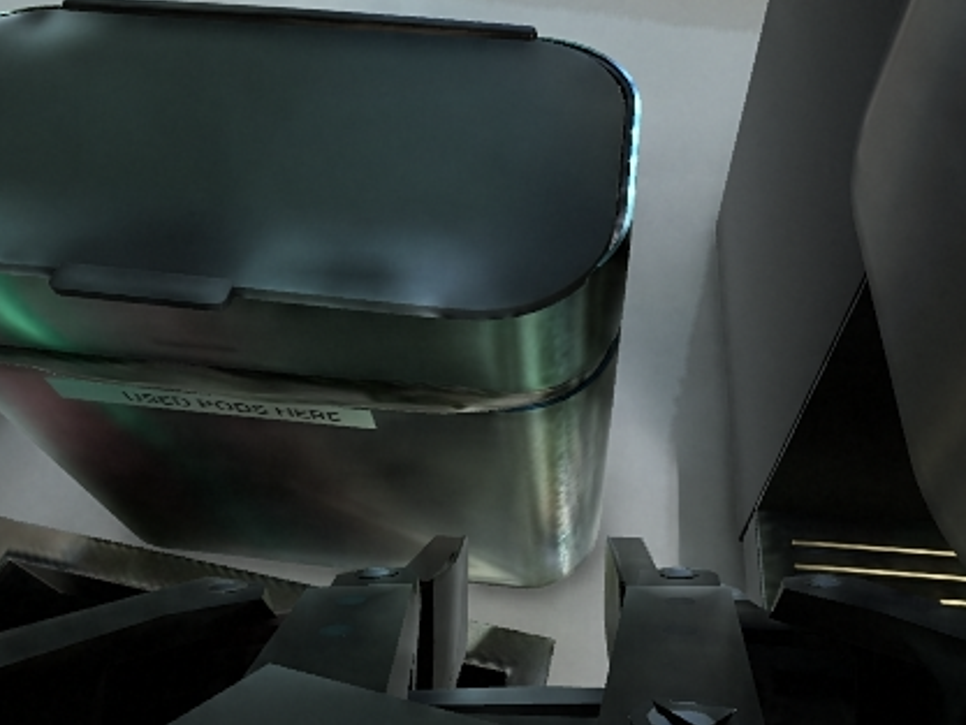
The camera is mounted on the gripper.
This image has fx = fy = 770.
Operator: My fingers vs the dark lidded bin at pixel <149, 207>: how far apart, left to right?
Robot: Left by 109 millimeters
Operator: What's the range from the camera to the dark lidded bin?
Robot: ~210 millimeters
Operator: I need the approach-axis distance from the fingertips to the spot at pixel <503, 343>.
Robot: ~56 millimeters
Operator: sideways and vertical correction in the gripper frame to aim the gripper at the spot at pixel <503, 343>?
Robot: Left by 12 millimeters, then up by 50 millimeters
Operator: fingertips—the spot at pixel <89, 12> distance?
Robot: ~257 millimeters
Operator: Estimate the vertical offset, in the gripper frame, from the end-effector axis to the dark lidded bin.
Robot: Up by 87 millimeters
